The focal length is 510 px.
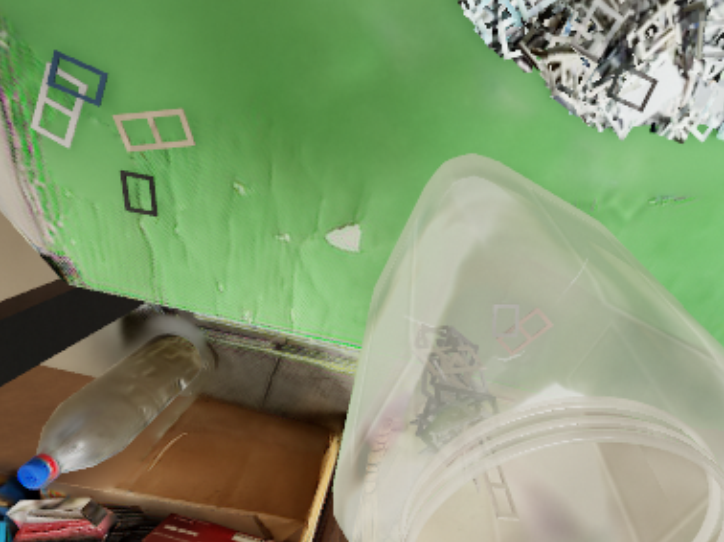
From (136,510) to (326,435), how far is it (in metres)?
0.28

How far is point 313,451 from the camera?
2.566 ft

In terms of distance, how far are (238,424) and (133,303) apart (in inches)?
11.73

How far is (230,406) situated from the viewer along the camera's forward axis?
0.86 m

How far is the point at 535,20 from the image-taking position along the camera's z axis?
8.88 inches

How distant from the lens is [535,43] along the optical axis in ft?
0.76

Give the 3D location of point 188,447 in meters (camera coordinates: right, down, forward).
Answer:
(-0.229, 0.261, 0.751)

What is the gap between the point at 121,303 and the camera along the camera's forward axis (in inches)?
23.31

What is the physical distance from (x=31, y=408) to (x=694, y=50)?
865mm

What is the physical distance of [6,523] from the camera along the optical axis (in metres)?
0.68

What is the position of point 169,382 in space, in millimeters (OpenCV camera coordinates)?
(-245, 166, 749)

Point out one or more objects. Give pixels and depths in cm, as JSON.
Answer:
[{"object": "clear bottle", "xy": [142, 391], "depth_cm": 69.6}, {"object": "clear plastic jar", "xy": [491, 339], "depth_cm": 10.4}]

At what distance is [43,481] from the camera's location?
56.7 centimetres

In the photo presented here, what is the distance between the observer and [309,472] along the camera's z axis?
2.403 ft
